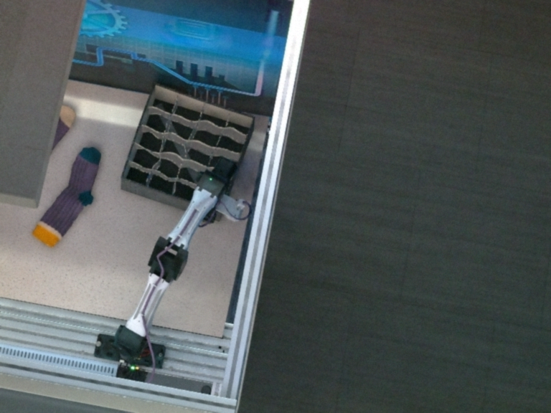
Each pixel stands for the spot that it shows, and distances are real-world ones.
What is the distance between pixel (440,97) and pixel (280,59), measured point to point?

1.45 metres

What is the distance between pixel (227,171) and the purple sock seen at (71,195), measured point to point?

0.54 metres

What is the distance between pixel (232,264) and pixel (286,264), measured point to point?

0.85 metres

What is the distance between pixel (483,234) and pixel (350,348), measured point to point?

0.64 metres

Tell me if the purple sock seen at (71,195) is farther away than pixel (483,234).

no

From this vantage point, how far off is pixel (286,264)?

5.27 metres

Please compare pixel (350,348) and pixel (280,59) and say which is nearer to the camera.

pixel (280,59)

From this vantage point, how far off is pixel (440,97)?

5.50 metres

